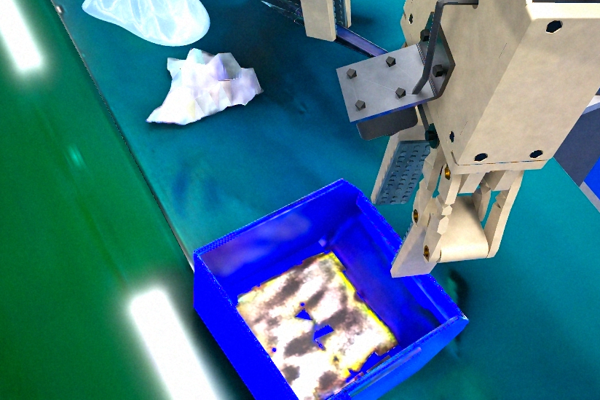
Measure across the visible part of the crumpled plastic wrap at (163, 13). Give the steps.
Real span ≈ 8.8 cm
Edges: (86, 13), (207, 13)
Span in the image = 207 − 86 = 121 px
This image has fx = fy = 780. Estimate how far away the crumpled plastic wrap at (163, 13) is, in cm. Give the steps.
Depth = focal length × real span ÷ span in the image = 780 × 8.8 ÷ 121 = 56.7 cm
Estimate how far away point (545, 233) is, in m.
0.554
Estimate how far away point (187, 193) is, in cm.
51.5
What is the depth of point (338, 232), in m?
0.504
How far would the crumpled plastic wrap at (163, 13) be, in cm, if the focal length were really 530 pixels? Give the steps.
Depth = focal length × real span ÷ span in the image = 530 × 8.8 ÷ 121 = 38.5 cm
